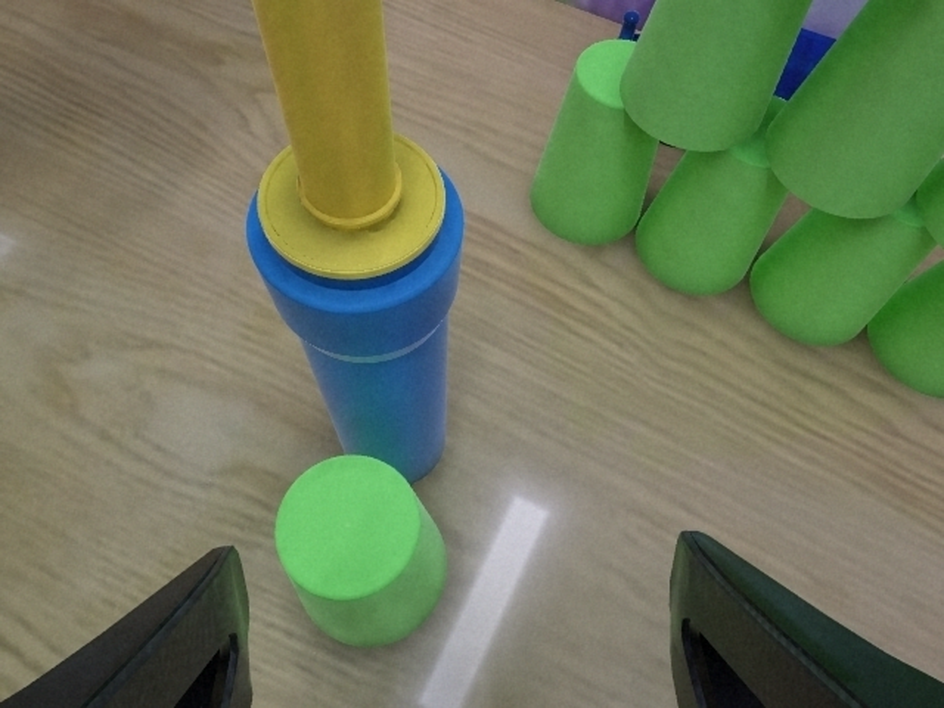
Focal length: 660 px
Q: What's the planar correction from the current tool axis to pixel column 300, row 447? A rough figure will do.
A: Go 3 in left and 4 in down.
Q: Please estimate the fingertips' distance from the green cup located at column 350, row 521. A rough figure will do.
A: The gap is 4 in.
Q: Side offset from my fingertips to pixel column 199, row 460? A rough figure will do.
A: Maybe 4 in left.
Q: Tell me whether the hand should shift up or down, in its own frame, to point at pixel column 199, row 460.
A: Move down.
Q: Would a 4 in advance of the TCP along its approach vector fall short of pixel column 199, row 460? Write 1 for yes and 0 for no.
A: 1
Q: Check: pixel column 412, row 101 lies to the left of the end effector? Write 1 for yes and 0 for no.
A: 1
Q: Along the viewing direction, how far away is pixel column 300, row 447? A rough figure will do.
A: Roughly 11 in.
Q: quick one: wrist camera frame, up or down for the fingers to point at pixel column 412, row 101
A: In the picture, up.
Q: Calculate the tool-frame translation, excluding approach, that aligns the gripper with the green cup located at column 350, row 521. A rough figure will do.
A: Shift 1 in left and 2 in down.
